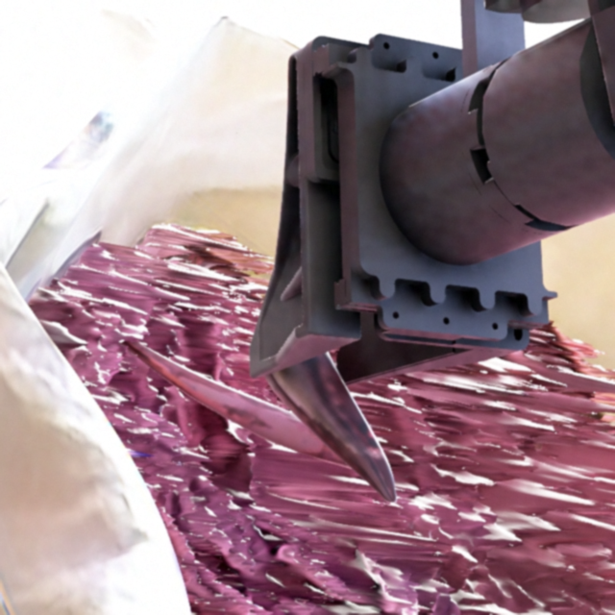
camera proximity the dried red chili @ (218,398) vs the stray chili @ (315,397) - the stray chili
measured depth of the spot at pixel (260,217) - 107.6cm
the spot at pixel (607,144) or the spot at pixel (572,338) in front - the spot at pixel (607,144)
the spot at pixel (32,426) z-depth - 65.1cm
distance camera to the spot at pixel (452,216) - 63.1cm
